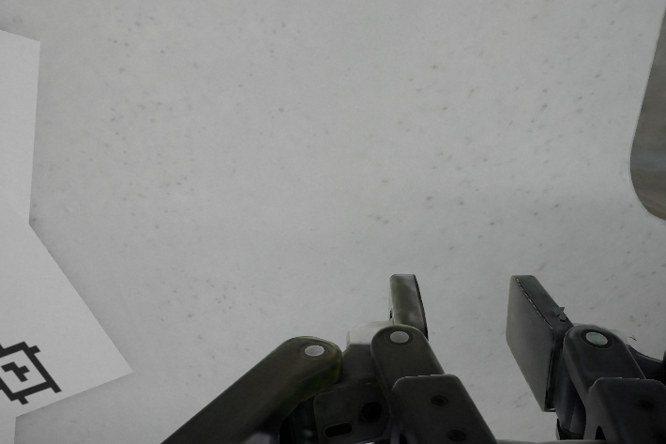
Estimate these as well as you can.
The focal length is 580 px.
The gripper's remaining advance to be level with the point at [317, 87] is 11 centimeters.
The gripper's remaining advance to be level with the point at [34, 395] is 12 centimeters.
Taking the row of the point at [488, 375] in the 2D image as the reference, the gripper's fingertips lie above it.
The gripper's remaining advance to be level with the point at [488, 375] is 13 centimeters.
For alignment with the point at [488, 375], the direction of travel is right.
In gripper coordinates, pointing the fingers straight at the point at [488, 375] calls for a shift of 4 centimeters to the right and 11 centimeters down.
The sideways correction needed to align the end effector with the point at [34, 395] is 21 centimeters to the left.
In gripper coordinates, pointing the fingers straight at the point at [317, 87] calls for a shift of 5 centimeters to the left and 5 centimeters up.
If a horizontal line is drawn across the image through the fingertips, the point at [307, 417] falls below it.
